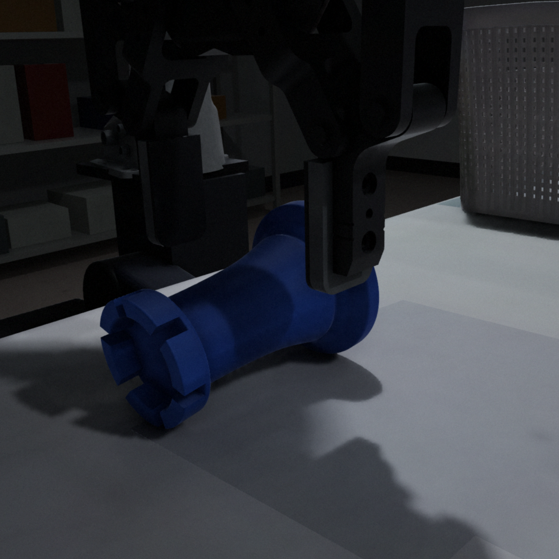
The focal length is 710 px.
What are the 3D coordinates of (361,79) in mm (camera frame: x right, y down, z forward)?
(19, -47, 169)

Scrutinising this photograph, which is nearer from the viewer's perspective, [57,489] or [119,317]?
[57,489]

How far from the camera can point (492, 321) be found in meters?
0.291

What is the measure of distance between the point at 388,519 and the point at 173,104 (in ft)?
0.499

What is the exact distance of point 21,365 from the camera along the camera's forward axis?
0.265 metres

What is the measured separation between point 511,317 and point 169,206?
0.484 ft

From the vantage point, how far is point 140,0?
0.697 ft

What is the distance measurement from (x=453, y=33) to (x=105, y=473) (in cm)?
14.5

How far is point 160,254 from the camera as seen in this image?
39.21 inches

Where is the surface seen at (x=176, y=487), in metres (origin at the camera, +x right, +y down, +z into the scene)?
(-0.027, 0.055, 0.188)

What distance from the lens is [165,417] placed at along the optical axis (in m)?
0.211

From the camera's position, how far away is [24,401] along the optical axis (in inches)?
9.33

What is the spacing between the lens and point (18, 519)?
0.581 feet

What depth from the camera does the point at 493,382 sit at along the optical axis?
0.240m

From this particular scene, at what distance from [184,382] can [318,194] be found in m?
0.063

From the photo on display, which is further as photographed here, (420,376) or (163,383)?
(420,376)

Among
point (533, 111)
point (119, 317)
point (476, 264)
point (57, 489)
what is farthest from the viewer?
point (533, 111)

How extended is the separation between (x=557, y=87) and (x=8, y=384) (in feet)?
1.103

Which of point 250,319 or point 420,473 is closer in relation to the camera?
point 420,473

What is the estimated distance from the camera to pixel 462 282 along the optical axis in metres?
0.339

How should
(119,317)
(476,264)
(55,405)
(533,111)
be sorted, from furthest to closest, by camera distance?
(533,111) > (476,264) > (55,405) > (119,317)

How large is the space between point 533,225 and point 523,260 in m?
0.078

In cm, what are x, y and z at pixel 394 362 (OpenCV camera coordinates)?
(4.1, 3.0, 25.7)
